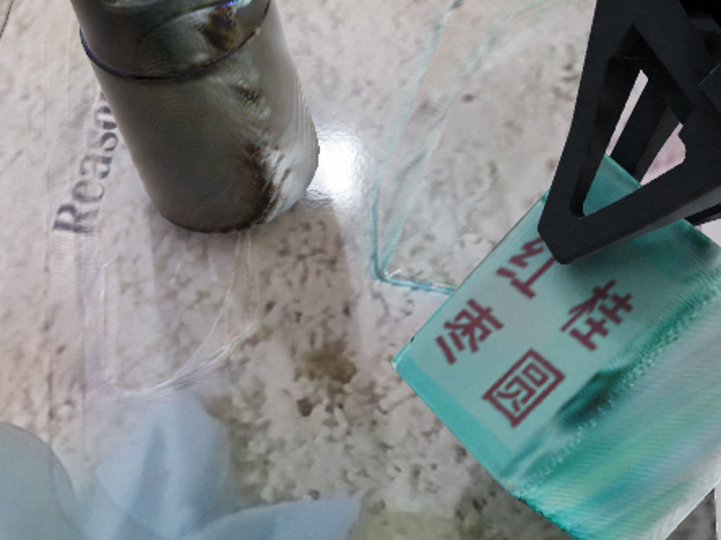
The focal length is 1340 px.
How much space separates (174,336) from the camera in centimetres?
54.2

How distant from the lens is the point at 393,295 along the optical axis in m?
0.538

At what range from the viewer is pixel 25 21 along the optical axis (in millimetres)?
668

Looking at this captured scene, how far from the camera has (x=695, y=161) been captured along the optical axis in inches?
13.25

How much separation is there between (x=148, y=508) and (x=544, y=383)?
18.1 cm

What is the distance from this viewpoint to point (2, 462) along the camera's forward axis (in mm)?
520

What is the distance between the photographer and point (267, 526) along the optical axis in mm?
487

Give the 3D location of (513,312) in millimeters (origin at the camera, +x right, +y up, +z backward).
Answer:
(46, -13, -399)

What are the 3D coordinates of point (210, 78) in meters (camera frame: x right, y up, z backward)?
(-0.056, 0.071, -0.499)

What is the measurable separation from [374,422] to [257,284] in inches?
3.29

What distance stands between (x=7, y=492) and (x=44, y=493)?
0.60 inches

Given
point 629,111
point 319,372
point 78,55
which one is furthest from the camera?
point 78,55

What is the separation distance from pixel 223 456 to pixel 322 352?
57 mm

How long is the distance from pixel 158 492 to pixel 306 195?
14.6 cm

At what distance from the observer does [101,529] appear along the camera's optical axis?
49.7cm

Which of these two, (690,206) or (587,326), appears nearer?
(690,206)

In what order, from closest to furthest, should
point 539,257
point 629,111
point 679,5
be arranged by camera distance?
point 679,5 < point 539,257 < point 629,111

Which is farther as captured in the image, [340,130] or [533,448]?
[340,130]

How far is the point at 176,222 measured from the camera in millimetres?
573

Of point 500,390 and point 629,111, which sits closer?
point 500,390

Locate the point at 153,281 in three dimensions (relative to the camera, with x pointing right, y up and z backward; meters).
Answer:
(-0.087, -0.005, -0.560)

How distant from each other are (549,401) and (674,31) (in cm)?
11.1

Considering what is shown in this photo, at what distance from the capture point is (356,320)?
53.3cm
